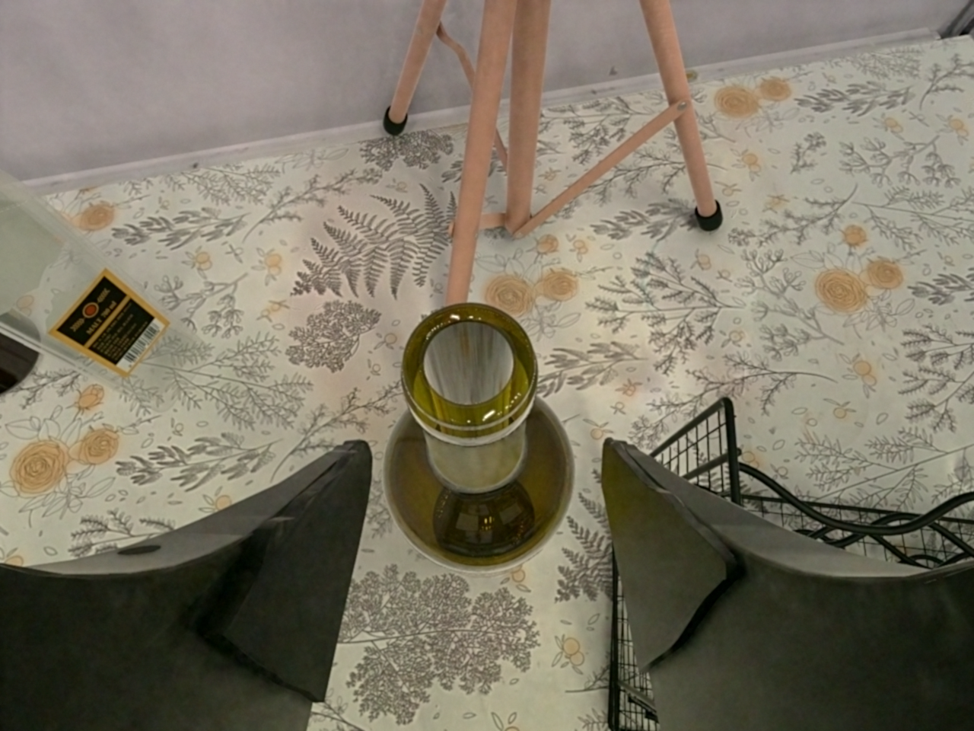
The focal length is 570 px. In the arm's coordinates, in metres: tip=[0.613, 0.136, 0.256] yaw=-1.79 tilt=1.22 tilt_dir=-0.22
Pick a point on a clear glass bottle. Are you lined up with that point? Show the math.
Clear glass bottle: at (125, 330)
Going straight down, the gripper lands at: (489, 528)
Offset right in the picture ≈ -0.219 m
Offset up in the picture ≈ 0.107 m
Picture right, in the arm's axes = (cos(yaw), sin(yaw)) = (cos(-1.79), sin(-1.79)) = (-0.217, -0.976)
Picture up, in the arm's axes = (-sin(yaw), cos(yaw)) = (0.976, -0.217)
Move = offset right · picture right + offset up · picture up = -0.219 · (-0.217, -0.976) + 0.107 · (0.976, -0.217) = (0.152, 0.191) m
Target = tip + move = (0.613, 0.136) + (0.152, 0.191) = (0.765, 0.327) m
Distance to move = √(0.152² + 0.191²) = 0.244 m
Lined up (within 0.02 m)? 0.244 ≥ 0.02, so no
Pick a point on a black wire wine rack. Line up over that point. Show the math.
Black wire wine rack: at (848, 526)
Going straight down, the gripper lands at: (489, 528)
Offset right in the picture ≈ 0.125 m
Offset up in the picture ≈ -0.015 m
Picture right, in the arm's axes = (cos(yaw), sin(yaw)) = (cos(-1.79), sin(-1.79)) = (-0.217, -0.976)
Picture up, in the arm's axes = (-sin(yaw), cos(yaw)) = (0.976, -0.217)
Move = offset right · picture right + offset up · picture up = 0.125 · (-0.217, -0.976) + (-0.015) · (0.976, -0.217) = (-0.042, -0.119) m
Target = tip + move = (0.613, 0.136) + (-0.042, -0.119) = (0.571, 0.017) m
Distance to move = √((-0.042)² + (-0.119)²) = 0.126 m
Already lined up (within 0.02 m)? 0.126 ≥ 0.02, so no
